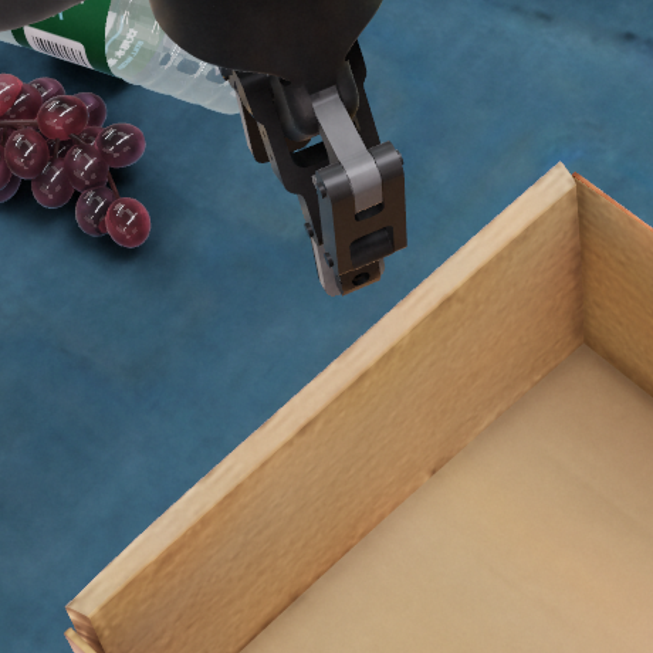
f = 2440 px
Please report the distance between the lens and the red grapes @ [27, 131]. -> approx. 1.054 metres
Is the spot at [328, 148] farther from the camera than the spot at [206, 207], or is it the other way around? -> the spot at [206, 207]
Give me the range from the camera to the spot at [406, 450]. -> approx. 0.949 metres
the depth at the spot at [280, 102]? -> approx. 0.753 metres
Along the viewing direction, how far away is the spot at [342, 304]? -> approx. 1.029 metres
What's the z-distance of the spot at [138, 506] from the camera? -> approx. 0.988 metres
Depth of the spot at [541, 525] from the viewer? -> approx. 0.958 metres
